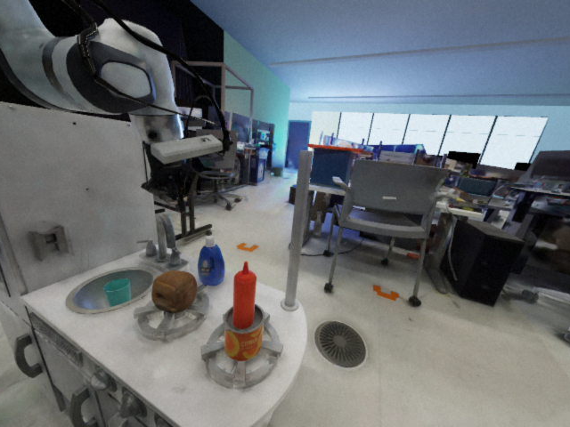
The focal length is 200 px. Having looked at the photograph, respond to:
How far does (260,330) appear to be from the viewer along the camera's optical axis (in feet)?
1.058

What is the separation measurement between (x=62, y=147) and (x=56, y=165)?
41 mm

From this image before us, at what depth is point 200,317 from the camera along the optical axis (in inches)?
15.93

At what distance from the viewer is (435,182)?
3.318 feet

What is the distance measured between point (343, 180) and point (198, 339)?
1.312m

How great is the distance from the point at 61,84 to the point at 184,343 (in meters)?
0.434

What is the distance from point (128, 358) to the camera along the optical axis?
1.098ft

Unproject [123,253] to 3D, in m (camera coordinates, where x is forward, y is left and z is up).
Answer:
(0.604, 0.476, -0.119)

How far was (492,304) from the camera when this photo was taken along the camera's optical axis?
3.977 ft

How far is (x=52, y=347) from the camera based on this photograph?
0.434 meters

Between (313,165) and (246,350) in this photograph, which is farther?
(313,165)

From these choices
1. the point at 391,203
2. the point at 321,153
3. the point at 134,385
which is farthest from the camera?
the point at 321,153

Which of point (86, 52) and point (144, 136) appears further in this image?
point (144, 136)

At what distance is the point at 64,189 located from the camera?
46.1cm

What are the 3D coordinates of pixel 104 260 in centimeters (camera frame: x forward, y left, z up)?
(56.3, 49.5, -12.8)

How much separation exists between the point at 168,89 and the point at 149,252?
442mm

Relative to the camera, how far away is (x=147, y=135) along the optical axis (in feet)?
1.265
